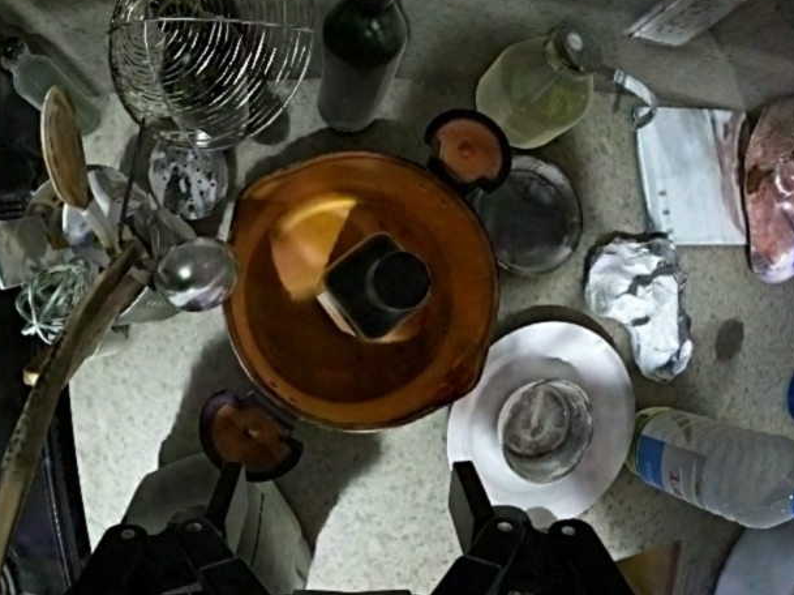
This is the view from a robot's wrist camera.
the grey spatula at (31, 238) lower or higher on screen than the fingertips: Higher
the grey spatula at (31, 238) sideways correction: 24 cm to the left
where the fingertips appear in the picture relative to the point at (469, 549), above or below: Above
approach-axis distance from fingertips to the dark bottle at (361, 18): 19 cm
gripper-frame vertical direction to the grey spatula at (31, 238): Up
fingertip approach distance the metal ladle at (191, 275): 14 cm
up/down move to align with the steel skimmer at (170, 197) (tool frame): 10 cm up
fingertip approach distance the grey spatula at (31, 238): 17 cm
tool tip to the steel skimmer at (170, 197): 23 cm
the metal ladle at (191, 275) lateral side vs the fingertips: Left
